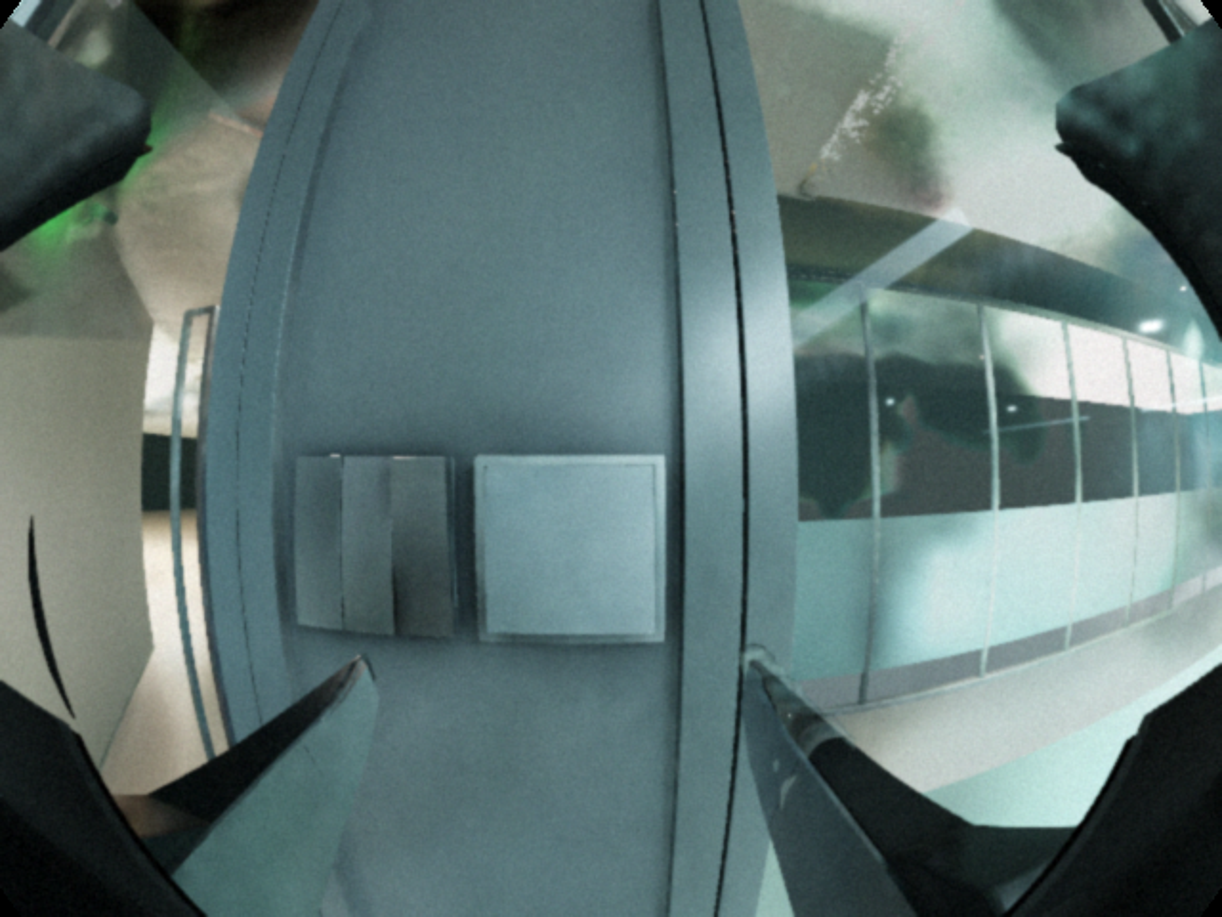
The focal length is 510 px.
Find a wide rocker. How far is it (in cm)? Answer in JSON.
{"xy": [554, 535], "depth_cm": 22.3}
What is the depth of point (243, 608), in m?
0.223
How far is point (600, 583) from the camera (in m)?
0.221
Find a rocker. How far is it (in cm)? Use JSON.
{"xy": [317, 472], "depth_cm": 22.7}
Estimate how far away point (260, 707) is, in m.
0.217
